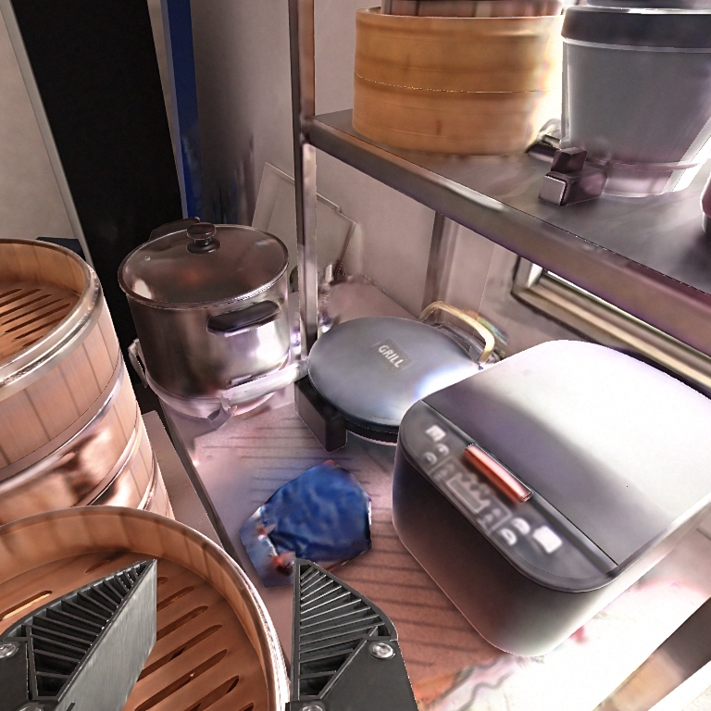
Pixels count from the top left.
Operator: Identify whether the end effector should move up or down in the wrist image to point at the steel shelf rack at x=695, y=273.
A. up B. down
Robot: A
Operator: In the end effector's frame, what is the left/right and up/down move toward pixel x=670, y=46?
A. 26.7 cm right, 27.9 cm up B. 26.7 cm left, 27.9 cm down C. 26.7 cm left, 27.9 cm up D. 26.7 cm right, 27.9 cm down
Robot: A
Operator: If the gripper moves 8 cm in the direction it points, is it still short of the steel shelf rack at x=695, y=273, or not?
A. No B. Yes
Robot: B
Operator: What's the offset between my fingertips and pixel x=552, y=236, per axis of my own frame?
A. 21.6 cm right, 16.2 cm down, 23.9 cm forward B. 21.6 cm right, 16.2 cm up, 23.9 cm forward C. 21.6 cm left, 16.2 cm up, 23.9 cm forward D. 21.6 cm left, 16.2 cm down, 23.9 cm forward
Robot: B
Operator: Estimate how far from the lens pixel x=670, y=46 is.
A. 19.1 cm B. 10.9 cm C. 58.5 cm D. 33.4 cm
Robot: D
